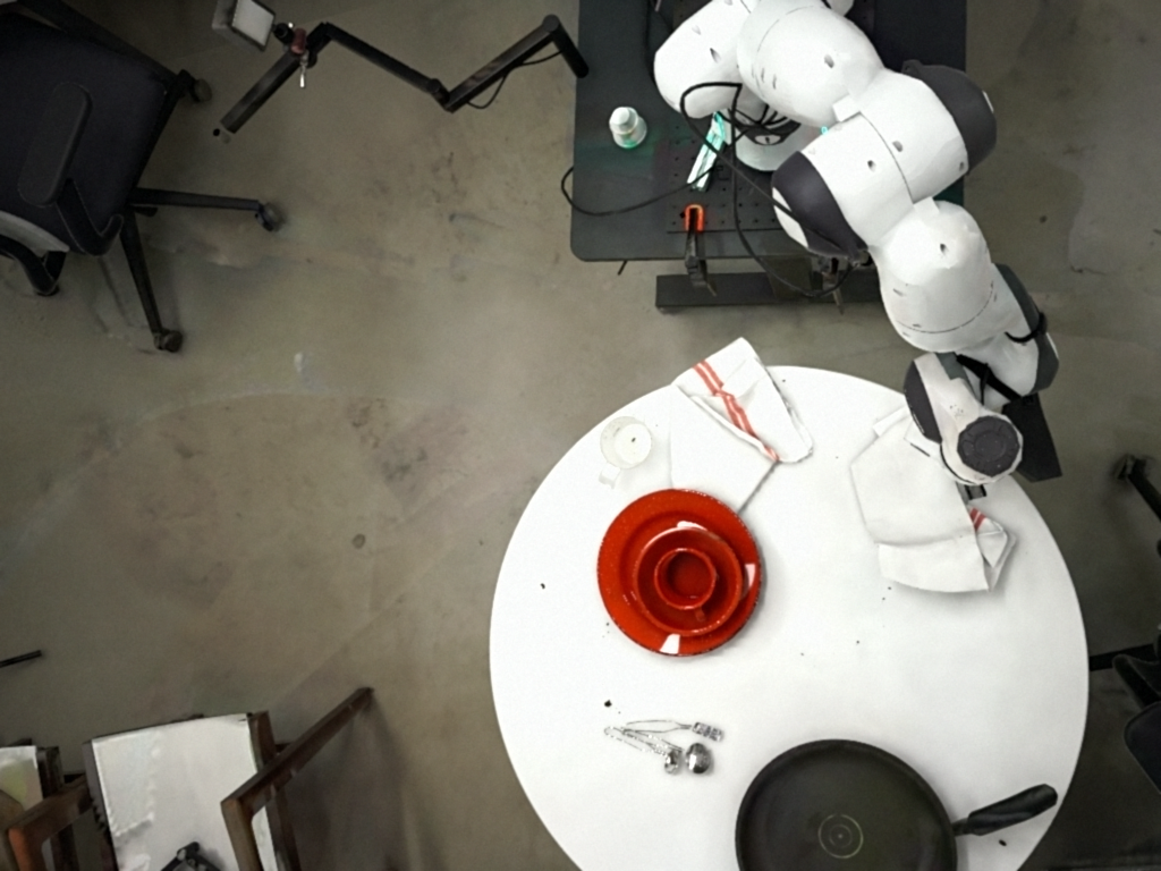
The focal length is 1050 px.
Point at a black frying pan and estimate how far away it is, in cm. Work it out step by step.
Position in the image: (893, 812)
Endpoints: (740, 805), (1054, 805)
Apparent size = 1054 − 740 = 314 px
Actual size ≈ 43.7 cm
Distance from the camera = focal length × actual size / apparent size = 1050 × 43.7 / 314 = 146.1 cm
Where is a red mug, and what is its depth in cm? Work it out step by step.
Position in the image: (681, 581)
Endpoints: (654, 574), (714, 589)
Apparent size = √((714 − 654)² + (589 − 574)²) = 62 px
Actual size ≈ 9.2 cm
Distance from the camera = focal length × actual size / apparent size = 1050 × 9.2 / 62 = 155.8 cm
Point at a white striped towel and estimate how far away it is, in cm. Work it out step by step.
Position in the image: (732, 409)
Endpoints: (682, 373), (758, 486)
Apparent size = √((758 − 682)² + (486 − 373)²) = 136 px
Actual size ≈ 21.6 cm
Distance from the camera = focal length × actual size / apparent size = 1050 × 21.6 / 136 = 166.8 cm
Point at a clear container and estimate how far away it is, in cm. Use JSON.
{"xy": [636, 426], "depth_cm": 170.3}
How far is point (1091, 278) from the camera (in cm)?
223.4
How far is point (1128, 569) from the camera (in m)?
2.183
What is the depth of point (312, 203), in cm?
270.3
